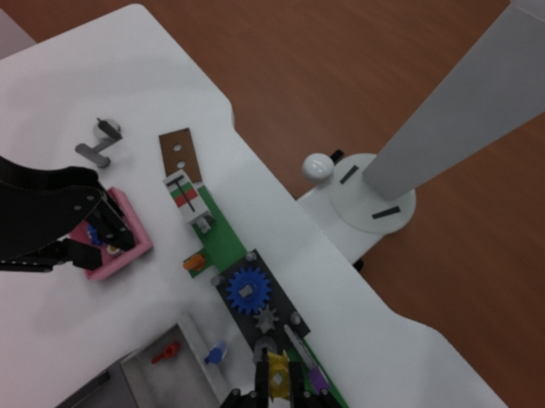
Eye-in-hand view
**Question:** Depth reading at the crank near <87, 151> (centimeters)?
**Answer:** ~28.6 cm

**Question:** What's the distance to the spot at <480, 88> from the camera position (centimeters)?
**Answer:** ~35.8 cm

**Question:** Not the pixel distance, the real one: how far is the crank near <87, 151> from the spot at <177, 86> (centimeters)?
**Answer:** ~19.0 cm

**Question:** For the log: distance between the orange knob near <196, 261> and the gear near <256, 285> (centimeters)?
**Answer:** ~7.1 cm

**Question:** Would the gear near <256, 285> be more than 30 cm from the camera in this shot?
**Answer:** nope

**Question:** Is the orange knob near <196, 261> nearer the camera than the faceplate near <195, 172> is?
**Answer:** yep

